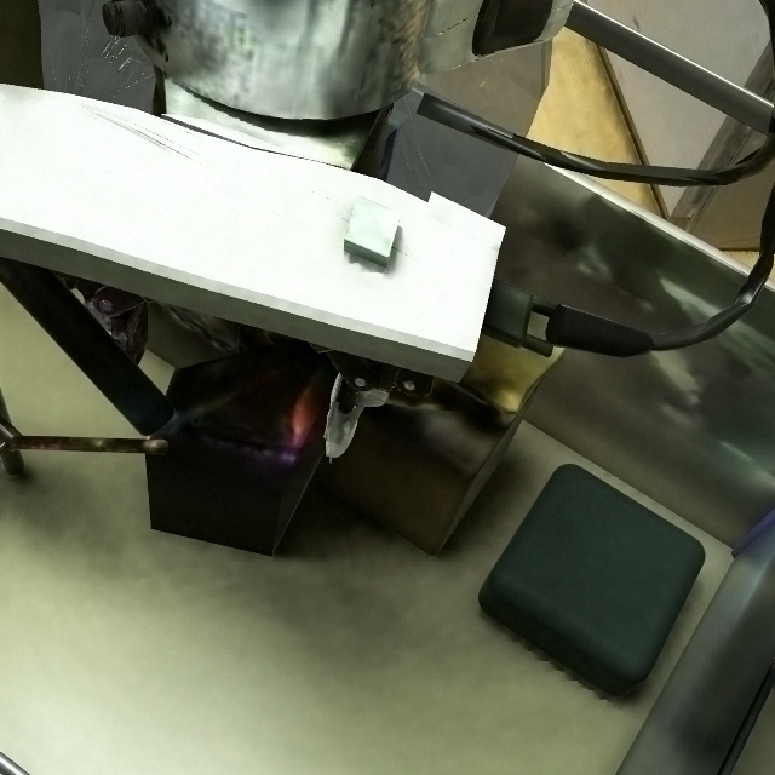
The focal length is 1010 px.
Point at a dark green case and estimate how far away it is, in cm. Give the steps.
Position in the image: (581, 544)
Edges: (516, 531), (671, 628)
Apparent span = sqrt((671 - 516)^2 + (628 - 531)^2) = 183 px
Actual span ≈ 8.5 cm
Distance from the camera = focal length * actual span / apparent span = 1010 * 8.5 / 183 = 46.9 cm
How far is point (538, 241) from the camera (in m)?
0.472
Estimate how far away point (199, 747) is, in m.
0.447
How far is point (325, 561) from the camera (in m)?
0.505
